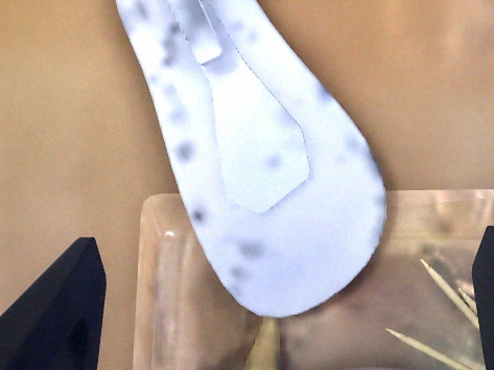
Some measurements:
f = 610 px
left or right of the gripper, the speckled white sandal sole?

left

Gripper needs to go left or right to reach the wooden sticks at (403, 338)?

right

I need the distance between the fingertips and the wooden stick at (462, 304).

roughly 62 millimeters

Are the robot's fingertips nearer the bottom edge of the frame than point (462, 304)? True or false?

false

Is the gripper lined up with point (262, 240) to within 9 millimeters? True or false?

false

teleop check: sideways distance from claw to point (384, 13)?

25 millimeters to the right

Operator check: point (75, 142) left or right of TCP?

left

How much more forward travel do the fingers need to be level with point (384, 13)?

roughly 59 millimeters

